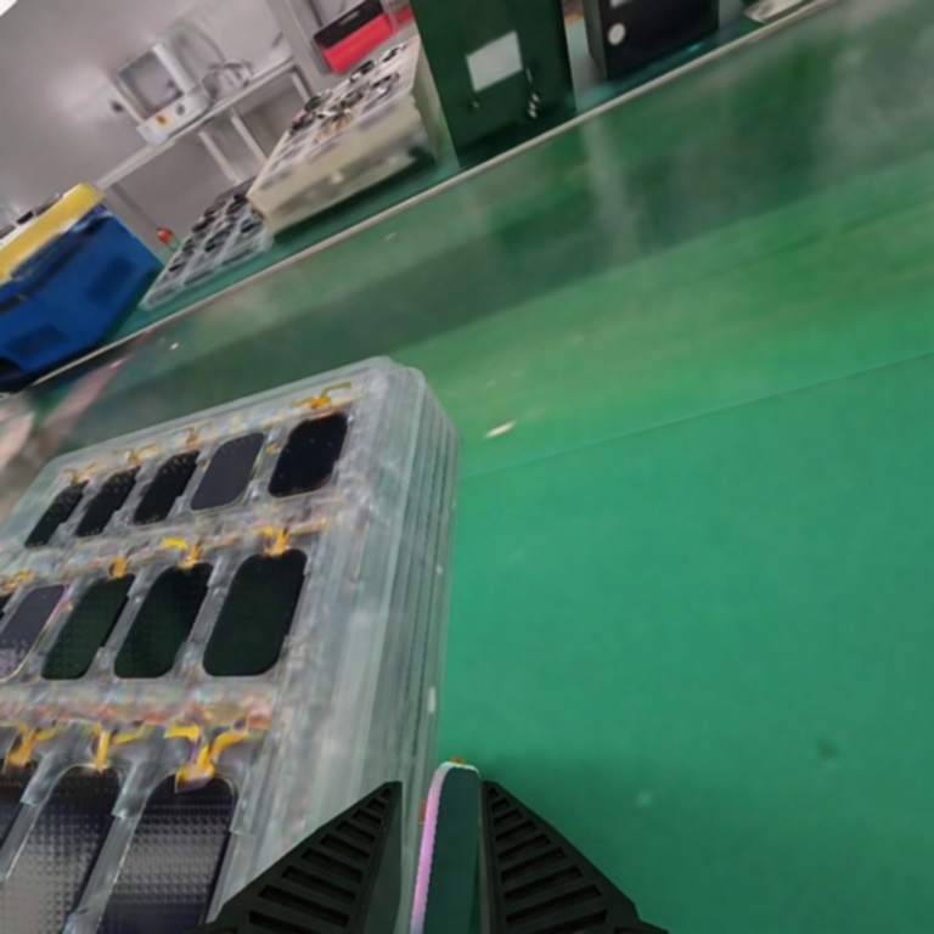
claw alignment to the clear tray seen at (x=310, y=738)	1.4 inches to the left; 0.8 inches up
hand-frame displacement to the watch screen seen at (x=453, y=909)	0.1 inches to the right; 1.2 inches down; 0.8 inches forward
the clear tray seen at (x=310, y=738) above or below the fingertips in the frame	above
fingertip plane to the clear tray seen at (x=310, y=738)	0.3 inches
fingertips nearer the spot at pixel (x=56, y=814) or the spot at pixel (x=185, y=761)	the spot at pixel (x=185, y=761)
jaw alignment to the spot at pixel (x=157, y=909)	2.9 inches to the left; 0.8 inches down
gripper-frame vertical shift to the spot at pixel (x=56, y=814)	0.6 inches down
